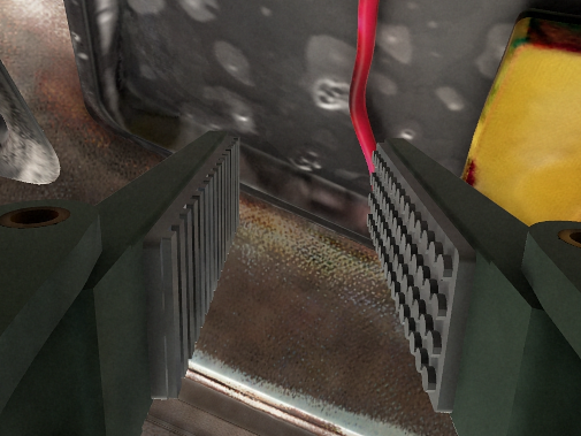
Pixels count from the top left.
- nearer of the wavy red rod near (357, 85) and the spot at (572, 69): the spot at (572, 69)
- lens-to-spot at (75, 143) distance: 0.293 m
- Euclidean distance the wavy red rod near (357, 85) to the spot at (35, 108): 0.180 m
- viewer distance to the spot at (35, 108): 0.278 m
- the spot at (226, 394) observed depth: 0.294 m
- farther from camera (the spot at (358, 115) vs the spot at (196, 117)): the spot at (196, 117)
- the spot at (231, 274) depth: 0.306 m
